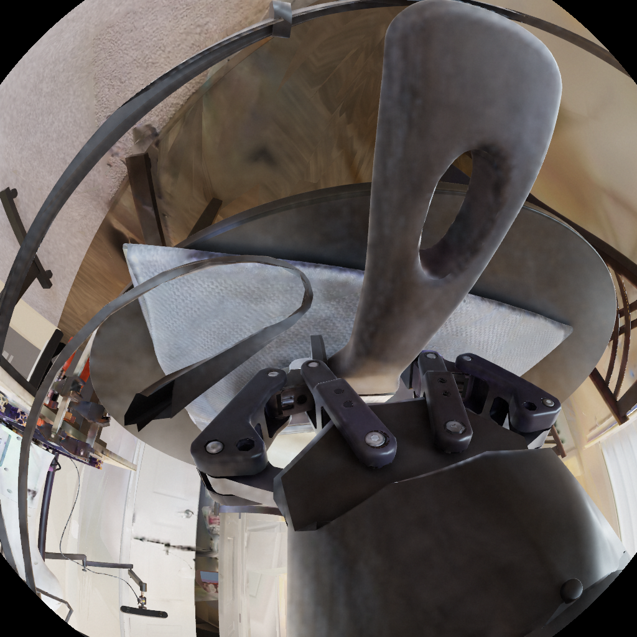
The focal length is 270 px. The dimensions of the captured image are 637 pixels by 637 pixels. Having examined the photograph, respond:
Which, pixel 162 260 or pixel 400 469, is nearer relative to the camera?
pixel 400 469

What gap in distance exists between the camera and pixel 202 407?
0.31 m

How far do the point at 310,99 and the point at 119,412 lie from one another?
2.957ft

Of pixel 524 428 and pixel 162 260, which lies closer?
pixel 524 428

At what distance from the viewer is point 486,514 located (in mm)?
26

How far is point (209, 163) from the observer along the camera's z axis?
0.74m

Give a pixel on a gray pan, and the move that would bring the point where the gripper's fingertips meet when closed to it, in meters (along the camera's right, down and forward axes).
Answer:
(496, 110), offset (0.001, -0.047, -0.146)

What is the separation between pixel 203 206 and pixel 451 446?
100.6 centimetres

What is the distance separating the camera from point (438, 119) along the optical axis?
0.03m

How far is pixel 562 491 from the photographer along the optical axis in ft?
0.08

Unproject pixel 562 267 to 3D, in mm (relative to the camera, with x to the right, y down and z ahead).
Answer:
(216, -45, 169)

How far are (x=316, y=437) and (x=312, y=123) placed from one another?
2.799ft

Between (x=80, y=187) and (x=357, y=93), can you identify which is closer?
(x=357, y=93)

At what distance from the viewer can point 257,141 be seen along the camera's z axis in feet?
2.31

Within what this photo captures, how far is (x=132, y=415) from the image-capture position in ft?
0.04

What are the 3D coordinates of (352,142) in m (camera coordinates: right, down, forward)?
(0.105, -0.544, 0.715)

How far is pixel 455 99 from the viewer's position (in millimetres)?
26

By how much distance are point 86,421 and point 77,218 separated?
888 mm
